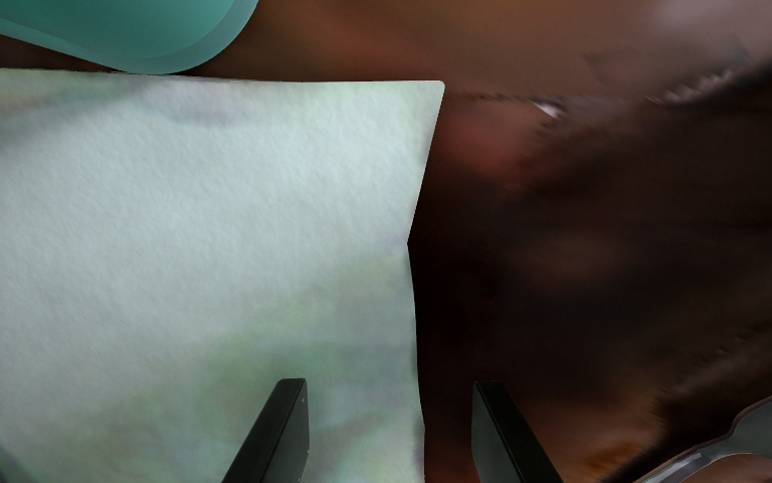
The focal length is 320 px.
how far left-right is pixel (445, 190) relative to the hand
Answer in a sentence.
Measured sideways from the fingers, the position of pixel (445, 190) is 15 millimetres to the right.
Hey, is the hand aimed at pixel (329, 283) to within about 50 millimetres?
Yes
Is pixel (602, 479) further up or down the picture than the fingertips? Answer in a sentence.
Pixel (602, 479) is further down in the picture.
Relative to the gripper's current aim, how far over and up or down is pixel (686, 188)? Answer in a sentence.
Aligning the claw with pixel (686, 188) in the gripper's frame takes 81 millimetres to the right and 54 millimetres up.
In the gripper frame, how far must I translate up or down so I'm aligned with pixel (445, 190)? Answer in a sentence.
From the hand camera's perspective, pixel (445, 190) is offset from the gripper centerline by 54 millimetres up.
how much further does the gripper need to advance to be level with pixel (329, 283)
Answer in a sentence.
The axial distance from the jaws to pixel (329, 283) is 16 millimetres.
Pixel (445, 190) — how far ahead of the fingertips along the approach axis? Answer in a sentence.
For the fingertips to be even with pixel (445, 190), the arm must advance 19 millimetres.
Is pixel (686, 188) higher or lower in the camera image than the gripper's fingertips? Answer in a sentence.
Pixel (686, 188) is higher in the camera image.
